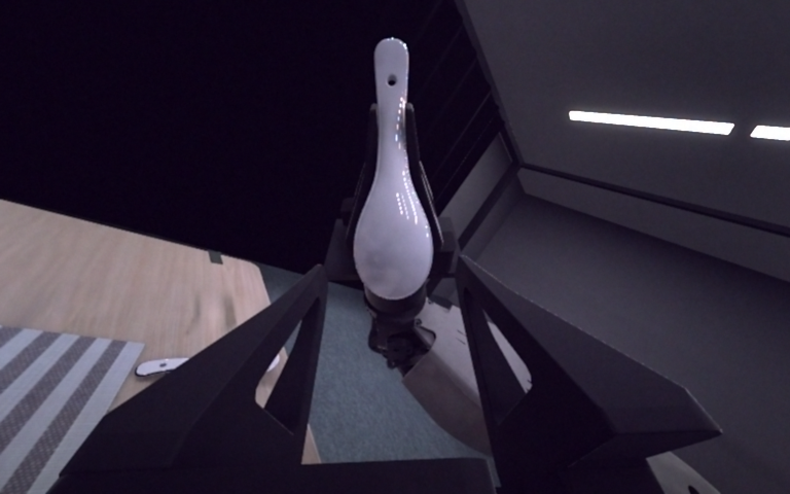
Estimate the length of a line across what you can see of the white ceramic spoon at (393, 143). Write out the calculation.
Actual size ~ 13.3 cm
Opposite edges: (393, 39), (393, 299)
Size in pixels = 299 - 39 = 260 px
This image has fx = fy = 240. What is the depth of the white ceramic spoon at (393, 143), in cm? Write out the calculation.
Distance from the camera = focal length * actual size / size in pixels = 240 * 13.3 / 260 = 12.3 cm
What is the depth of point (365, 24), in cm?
108.2
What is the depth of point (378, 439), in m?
1.08
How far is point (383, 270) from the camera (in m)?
0.12
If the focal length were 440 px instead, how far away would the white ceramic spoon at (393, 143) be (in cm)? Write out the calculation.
Distance from the camera = focal length * actual size / size in pixels = 440 * 13.3 / 260 = 22.5 cm
